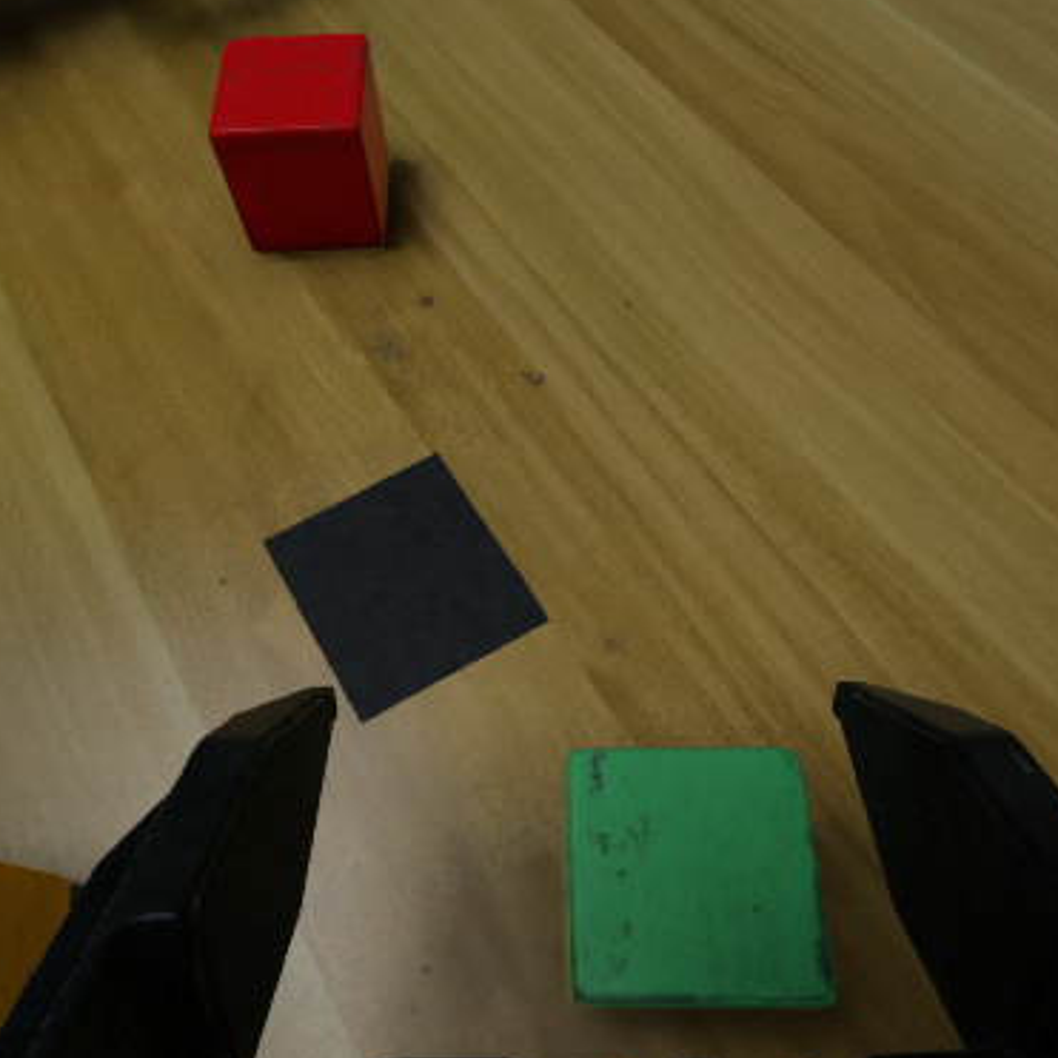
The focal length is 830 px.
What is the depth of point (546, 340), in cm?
23.3
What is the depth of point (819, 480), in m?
0.210
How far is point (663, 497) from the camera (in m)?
0.210
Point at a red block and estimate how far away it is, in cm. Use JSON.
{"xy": [269, 115], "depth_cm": 21.6}
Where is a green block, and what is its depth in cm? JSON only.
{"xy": [640, 871], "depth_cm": 13.4}
